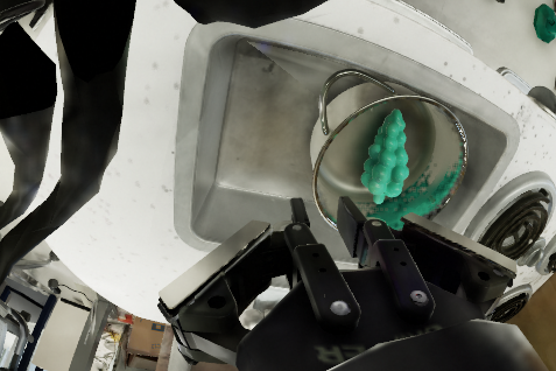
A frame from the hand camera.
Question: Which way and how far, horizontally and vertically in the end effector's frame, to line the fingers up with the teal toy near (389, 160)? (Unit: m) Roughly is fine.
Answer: 0.07 meters to the right, 0.02 meters up

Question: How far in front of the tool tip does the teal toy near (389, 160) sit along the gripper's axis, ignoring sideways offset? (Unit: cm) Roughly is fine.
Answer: 5 centimeters

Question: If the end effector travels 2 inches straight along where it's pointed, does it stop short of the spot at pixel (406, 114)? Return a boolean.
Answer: True

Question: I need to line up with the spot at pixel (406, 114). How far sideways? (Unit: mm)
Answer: 91 millimeters to the right

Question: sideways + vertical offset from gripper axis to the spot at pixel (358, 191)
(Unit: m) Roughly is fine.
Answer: 0.06 meters to the right, 0.02 meters down

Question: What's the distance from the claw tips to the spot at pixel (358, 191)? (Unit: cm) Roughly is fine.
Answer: 11 centimeters

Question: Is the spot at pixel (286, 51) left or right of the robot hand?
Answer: Left

